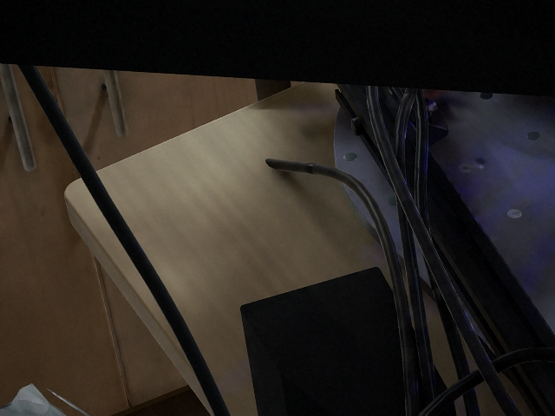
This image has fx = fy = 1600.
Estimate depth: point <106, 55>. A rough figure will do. roughly 31 cm
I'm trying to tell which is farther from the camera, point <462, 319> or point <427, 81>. point <462, 319>
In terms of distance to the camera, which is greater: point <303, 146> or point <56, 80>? point <56, 80>
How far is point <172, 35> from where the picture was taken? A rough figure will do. roughly 30 cm
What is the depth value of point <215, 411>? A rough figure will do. roughly 55 cm
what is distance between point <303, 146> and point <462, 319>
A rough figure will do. roughly 22 cm
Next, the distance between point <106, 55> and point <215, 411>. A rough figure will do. roughly 26 cm
